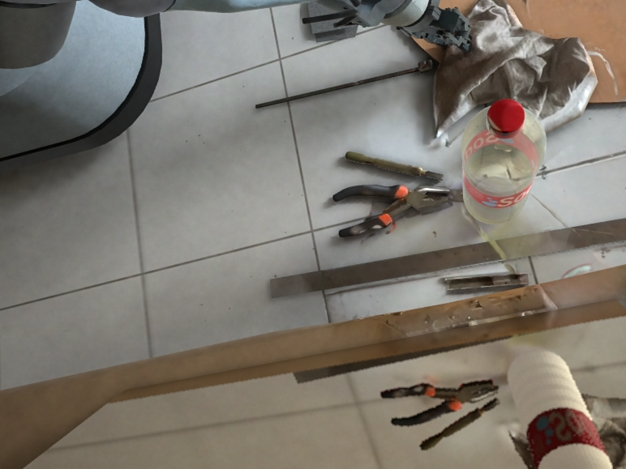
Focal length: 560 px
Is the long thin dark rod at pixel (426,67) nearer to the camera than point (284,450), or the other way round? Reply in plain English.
Pretty sure it's point (284,450).
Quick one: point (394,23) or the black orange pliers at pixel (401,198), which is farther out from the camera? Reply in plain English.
The black orange pliers at pixel (401,198) is deeper.
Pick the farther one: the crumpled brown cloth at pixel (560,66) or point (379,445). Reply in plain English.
The crumpled brown cloth at pixel (560,66) is deeper.
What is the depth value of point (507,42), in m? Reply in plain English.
About 0.791 m from the camera.
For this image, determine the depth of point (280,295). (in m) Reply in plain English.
It's roughly 0.869 m from the lens.
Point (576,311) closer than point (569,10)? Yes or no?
Yes
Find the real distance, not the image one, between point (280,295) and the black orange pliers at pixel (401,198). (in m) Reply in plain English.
Looks like 0.236 m.
